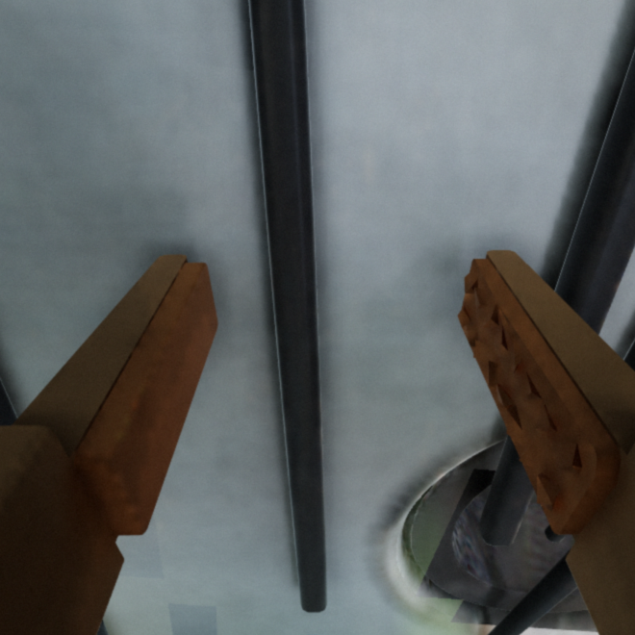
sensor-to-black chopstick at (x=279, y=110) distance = 0.055 m.
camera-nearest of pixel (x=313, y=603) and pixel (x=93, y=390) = Pixel (x=93, y=390).
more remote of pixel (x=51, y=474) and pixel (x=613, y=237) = Pixel (x=613, y=237).
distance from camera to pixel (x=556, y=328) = 0.047 m.
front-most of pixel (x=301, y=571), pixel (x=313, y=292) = Pixel (x=313, y=292).
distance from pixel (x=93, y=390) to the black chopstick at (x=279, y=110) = 0.041 m.
